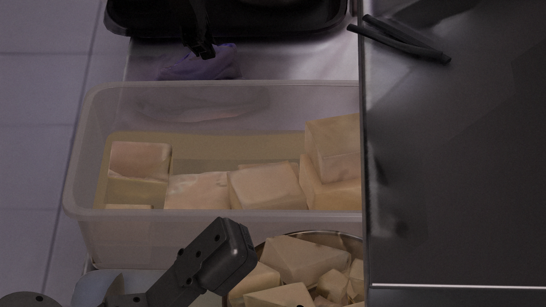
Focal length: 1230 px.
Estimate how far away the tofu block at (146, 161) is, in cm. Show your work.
Real size ≈ 7.4 cm
Endpoints: (110, 158), (170, 163)
Size in the image = √((170 - 110)² + (163 - 158)²) = 60 px
Distance = focal length × real size / size in the image = 1230 × 7.4 / 60 = 151.7 cm
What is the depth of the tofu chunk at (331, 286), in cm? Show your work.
Real size ≈ 2.9 cm
Endpoints: (324, 298), (340, 272)
Size in the image = √((340 - 324)² + (298 - 272)²) = 31 px
Distance = focal length × real size / size in the image = 1230 × 2.9 / 31 = 115.1 cm
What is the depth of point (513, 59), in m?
0.930
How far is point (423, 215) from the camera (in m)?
0.796
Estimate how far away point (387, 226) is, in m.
0.787
